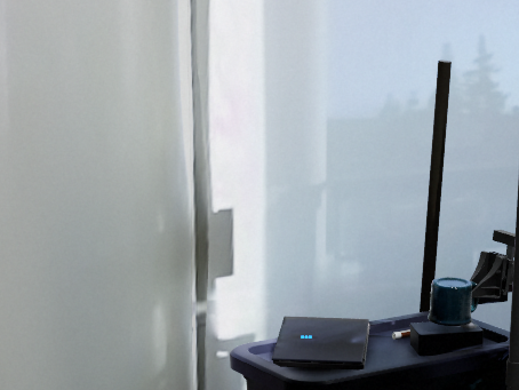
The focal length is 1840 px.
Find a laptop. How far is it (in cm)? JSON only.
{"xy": [335, 334], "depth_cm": 442.6}
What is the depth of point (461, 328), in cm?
437.0
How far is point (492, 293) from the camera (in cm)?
441.3
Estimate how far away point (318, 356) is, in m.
4.29
